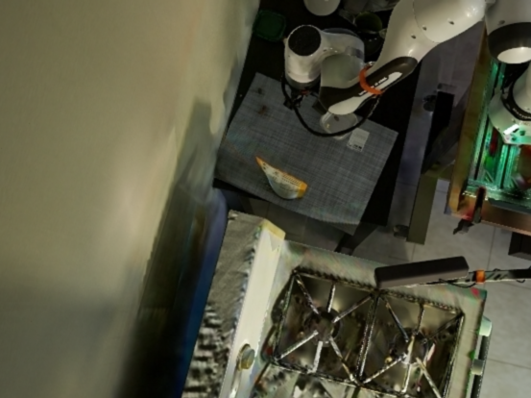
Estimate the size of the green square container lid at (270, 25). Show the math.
Physical size ~ 9.7 cm
Edge pixels: (254, 19), (285, 31)
Size in the image = sqrt((285 - 254)**2 + (31 - 19)**2) = 33 px
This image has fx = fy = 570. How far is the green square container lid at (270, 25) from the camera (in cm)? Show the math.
Depth = focal length * physical size / size in the image = 570 * 9.7 / 33 = 167.5 cm
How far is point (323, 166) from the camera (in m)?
1.624
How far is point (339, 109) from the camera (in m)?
1.269
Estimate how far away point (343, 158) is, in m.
1.628
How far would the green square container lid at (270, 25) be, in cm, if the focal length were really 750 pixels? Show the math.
Depth = focal length * physical size / size in the image = 750 * 9.7 / 33 = 220.5 cm
